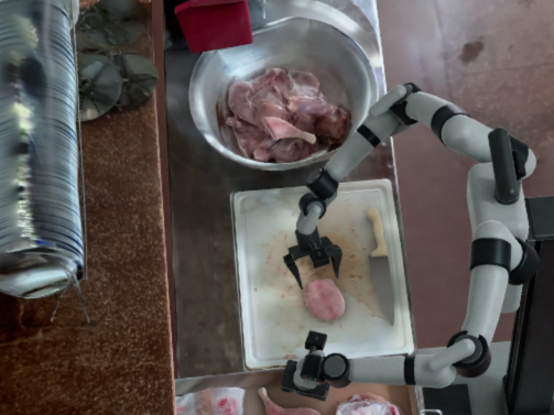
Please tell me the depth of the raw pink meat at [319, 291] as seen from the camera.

Approximately 14.2 ft.

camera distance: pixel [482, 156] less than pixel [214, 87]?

Yes

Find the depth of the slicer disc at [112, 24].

14.8 ft from the camera.

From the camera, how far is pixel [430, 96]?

Around 13.7 ft.

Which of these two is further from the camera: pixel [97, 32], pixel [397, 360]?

It's pixel [97, 32].

